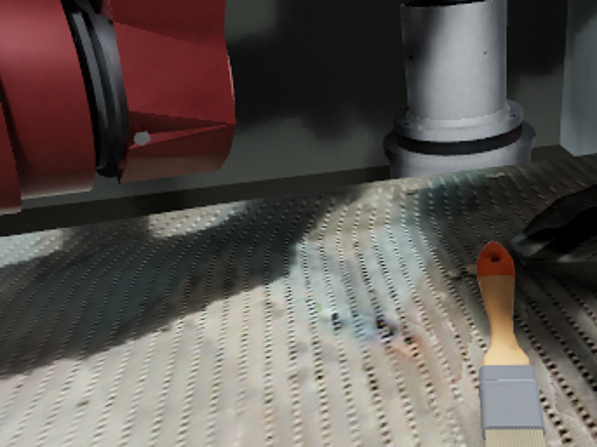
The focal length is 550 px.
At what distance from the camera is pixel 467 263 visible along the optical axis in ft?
1.01

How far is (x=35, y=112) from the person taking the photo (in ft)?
0.56

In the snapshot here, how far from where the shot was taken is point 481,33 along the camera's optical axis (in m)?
0.49

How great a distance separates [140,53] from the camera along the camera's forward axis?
18.4cm

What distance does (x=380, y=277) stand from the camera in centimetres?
31.3

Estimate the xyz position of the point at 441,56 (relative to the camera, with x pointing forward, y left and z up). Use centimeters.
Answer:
(50.1, -14.1, 14.8)

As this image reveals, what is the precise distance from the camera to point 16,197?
184 millimetres

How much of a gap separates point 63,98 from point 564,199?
0.904 ft

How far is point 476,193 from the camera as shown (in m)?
0.40

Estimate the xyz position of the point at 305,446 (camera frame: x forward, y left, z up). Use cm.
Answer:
(20.9, -0.7, -8.9)

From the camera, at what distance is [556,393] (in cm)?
20.0

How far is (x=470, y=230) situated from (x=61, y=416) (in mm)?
245

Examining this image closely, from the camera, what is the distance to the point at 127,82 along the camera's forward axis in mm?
183

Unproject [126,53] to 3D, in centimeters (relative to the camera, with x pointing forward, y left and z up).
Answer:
(18.2, 4.4, 4.7)
